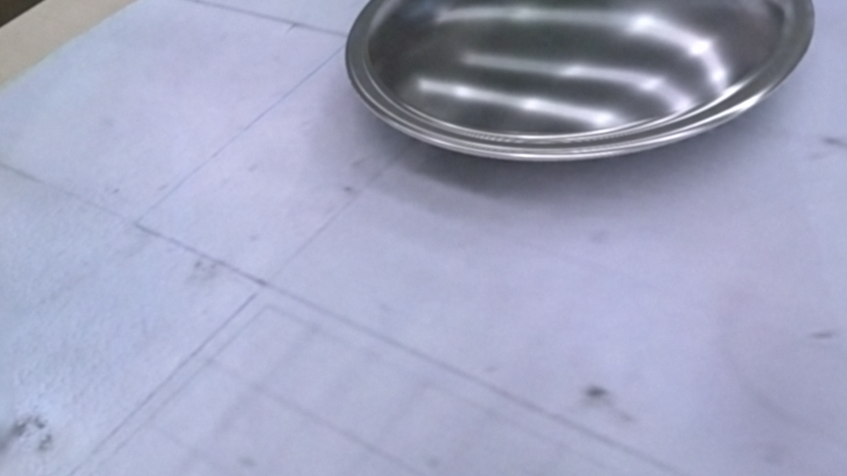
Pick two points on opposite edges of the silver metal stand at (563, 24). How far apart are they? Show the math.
Physical size ~ 15.1 cm
Endpoints: (353, 24), (814, 24)
Apparent size = 814 - 353 = 461 px
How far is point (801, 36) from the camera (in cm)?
26.0
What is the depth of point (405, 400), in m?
0.226
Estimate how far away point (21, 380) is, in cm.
25.9
